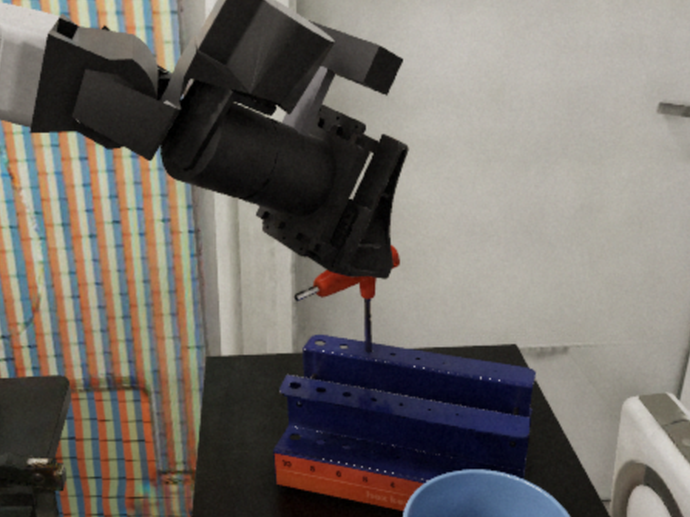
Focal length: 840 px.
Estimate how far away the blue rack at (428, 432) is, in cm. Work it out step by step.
Actual span ~ 18.9 cm
Edge pixels: (289, 410), (527, 449)
Span in pixels = sqrt((527 - 289)**2 + (449 - 410)**2) = 241 px
Distance = focal length * actual span / span in pixels = 840 * 18.9 / 241 = 65.9 cm
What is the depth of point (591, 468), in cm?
199.1
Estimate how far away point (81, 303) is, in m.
1.497
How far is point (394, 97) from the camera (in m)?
1.567
